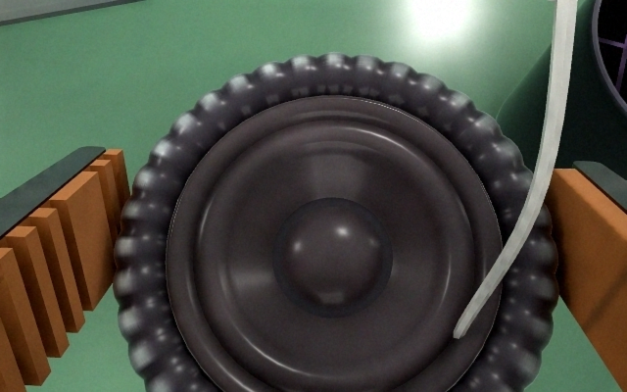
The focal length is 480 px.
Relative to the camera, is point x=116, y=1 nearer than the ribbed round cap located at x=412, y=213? nope
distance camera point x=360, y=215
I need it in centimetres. 7.0 centimetres
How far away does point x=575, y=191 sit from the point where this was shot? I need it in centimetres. 6.1 centimetres
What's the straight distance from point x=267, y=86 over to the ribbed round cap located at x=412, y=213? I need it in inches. 1.1 inches
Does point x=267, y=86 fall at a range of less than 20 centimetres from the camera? yep
